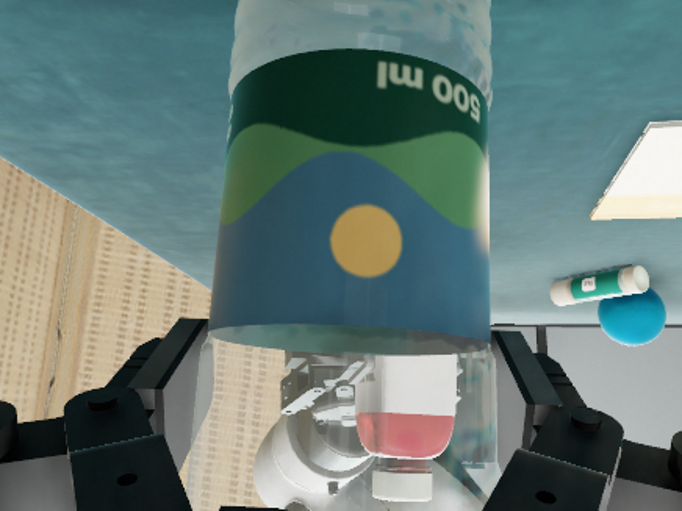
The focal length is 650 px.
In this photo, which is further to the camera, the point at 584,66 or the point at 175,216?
the point at 175,216

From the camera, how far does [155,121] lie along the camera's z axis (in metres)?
0.319

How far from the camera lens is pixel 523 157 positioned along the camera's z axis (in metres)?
0.350

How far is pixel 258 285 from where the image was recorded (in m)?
0.126

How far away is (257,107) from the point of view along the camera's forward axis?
13.9cm

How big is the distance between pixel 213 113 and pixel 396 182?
8.00 inches

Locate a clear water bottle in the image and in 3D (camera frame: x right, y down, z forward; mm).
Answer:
[343, 336], at (1, 15, 118)

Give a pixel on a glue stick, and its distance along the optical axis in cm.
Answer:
(637, 282), 57.7 cm

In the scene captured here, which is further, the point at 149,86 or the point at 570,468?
the point at 149,86

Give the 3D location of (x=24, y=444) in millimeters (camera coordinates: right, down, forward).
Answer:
(-51, 30, 106)

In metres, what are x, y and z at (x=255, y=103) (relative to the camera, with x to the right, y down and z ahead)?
(-0.018, -0.033, 0.139)

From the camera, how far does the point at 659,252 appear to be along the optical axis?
0.540m

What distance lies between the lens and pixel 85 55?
261 millimetres

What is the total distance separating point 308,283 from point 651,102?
23.1cm

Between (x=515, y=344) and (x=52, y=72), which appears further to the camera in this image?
(x=52, y=72)

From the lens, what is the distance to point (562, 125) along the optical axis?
311 mm

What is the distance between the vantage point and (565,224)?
469 millimetres

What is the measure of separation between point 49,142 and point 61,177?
0.181 ft

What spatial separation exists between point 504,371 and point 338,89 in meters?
0.066
